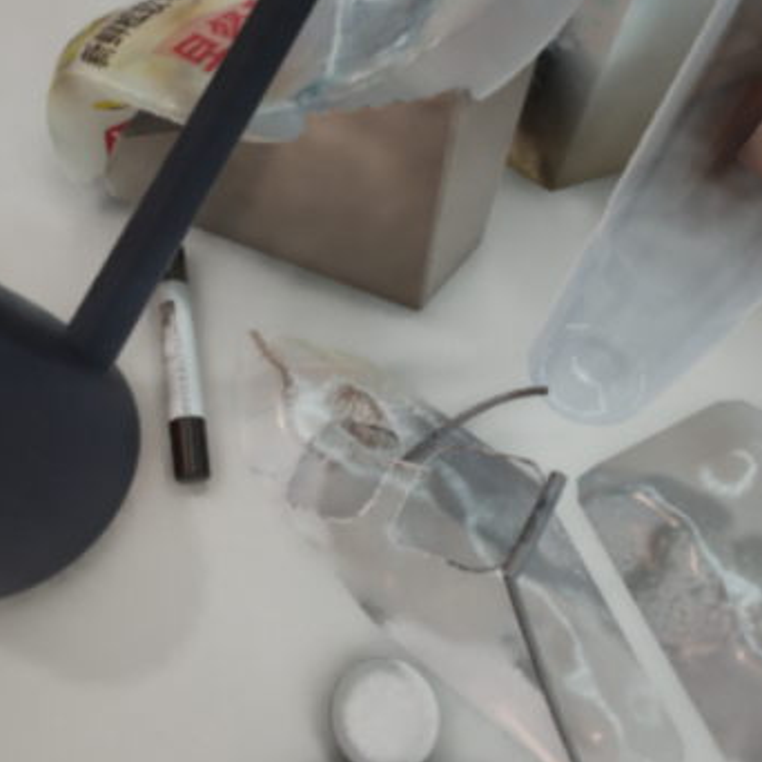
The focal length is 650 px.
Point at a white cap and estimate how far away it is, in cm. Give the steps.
Location: (373, 734)
Edge pixels: (329, 717), (438, 717)
Size in pixels = 438 − 329 = 109 px
Physical size ≈ 4.3 cm
Distance = focal length × physical size / size in pixels = 650 × 4.3 / 109 = 25.6 cm
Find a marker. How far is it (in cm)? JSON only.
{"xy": [181, 382], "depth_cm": 31.8}
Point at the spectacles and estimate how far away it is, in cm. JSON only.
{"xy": [480, 489], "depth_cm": 23.8}
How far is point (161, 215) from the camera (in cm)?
23.8
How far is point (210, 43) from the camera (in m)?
0.286
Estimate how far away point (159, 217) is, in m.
0.239
